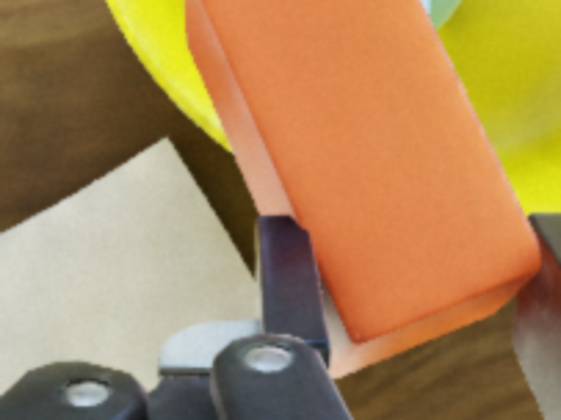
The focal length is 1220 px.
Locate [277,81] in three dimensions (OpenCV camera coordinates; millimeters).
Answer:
(0, -17, 165)

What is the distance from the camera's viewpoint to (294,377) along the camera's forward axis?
12.0cm

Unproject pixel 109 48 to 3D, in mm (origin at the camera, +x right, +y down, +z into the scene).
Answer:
(-47, -44, 330)

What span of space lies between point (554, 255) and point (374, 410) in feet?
0.53

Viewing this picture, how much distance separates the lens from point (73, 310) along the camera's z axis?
0.31 metres

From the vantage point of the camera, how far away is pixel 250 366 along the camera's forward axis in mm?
122

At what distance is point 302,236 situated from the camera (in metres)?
0.16

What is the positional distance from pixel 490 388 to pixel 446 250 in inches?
6.31

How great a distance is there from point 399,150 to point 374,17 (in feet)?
0.06

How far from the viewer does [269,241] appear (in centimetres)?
15.6

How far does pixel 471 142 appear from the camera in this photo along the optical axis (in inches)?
6.45

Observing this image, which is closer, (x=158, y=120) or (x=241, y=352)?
(x=241, y=352)

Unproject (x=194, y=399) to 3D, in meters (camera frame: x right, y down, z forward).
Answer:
(-0.009, 0.020, 0.127)

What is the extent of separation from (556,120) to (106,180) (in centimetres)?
11.9

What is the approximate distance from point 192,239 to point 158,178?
1.9cm

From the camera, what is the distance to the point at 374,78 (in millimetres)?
166

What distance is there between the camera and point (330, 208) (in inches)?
6.30

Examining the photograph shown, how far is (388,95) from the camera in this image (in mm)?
165

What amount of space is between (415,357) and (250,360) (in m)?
0.19
